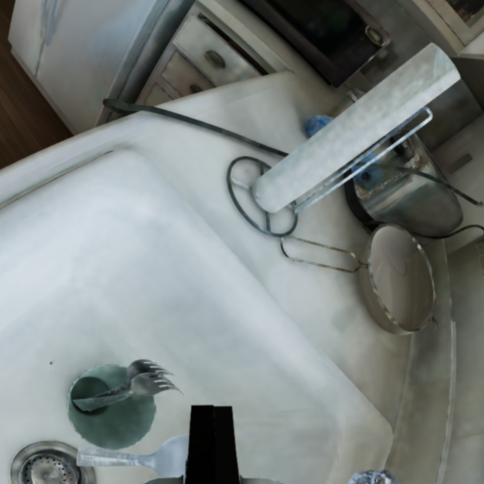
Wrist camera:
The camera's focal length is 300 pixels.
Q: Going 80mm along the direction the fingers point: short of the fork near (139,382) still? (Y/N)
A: Y
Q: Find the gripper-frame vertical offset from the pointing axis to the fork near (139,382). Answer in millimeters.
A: 121 down
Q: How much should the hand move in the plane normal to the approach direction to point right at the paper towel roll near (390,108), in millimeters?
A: 179 to the right and 142 up
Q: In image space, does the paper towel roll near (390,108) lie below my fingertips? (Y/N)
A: N
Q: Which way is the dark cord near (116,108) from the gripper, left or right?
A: left
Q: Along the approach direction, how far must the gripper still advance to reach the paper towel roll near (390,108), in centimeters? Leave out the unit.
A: 18.6
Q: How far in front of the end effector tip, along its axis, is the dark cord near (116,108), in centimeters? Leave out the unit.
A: 30.2
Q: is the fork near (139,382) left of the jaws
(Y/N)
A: Y
